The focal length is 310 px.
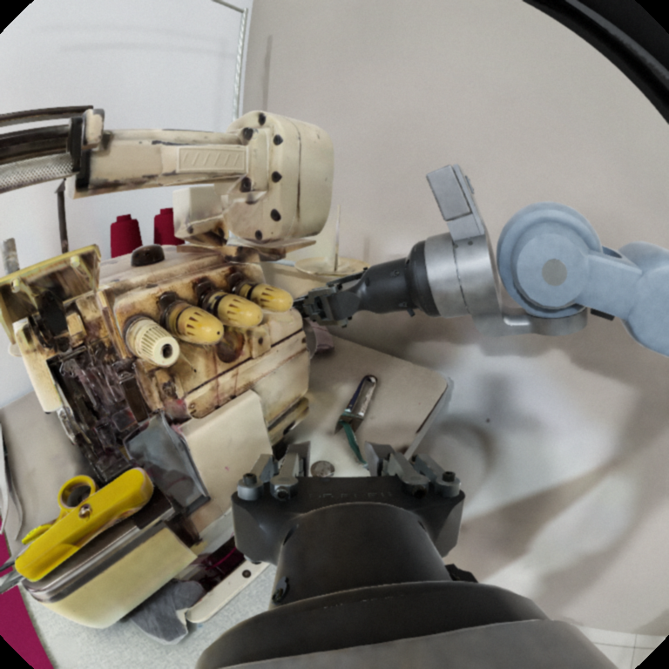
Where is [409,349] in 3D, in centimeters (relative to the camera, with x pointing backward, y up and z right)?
(-49.5, -2.5, 12.3)

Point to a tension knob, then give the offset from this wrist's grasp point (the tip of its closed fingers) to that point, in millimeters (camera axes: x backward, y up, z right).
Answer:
(192, 319), offset (69, 90, -78)

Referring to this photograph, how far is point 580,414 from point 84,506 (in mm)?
551

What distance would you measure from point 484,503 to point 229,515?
0.510 meters

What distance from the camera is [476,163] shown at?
0.333 m

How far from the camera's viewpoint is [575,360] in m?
0.337

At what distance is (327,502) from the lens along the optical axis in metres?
0.104

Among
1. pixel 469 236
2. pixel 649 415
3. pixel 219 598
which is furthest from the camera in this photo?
pixel 649 415

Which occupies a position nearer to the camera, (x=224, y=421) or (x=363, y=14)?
(x=224, y=421)

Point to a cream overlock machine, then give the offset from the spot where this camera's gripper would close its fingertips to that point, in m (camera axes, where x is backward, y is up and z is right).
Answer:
(75, 366), offset (0.090, 0.064, -0.148)

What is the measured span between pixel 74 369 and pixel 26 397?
0.494 ft

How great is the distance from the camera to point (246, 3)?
377 millimetres

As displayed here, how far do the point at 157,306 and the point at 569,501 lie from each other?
655mm

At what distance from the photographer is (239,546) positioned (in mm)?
97

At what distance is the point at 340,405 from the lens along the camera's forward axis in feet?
1.159

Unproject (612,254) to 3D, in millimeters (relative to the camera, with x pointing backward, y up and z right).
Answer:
(-179, 67, 232)

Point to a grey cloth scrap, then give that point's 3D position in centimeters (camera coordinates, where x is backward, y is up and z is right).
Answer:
[163,609], at (-12.4, -18.1, -11.3)

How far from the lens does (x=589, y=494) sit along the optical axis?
0.360m

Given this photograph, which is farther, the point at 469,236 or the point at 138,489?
the point at 469,236

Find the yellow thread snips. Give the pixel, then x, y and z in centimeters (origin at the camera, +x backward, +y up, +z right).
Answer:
(133,497), at (-11.7, -8.2, -10.0)

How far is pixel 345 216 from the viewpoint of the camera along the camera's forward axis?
47.8 centimetres
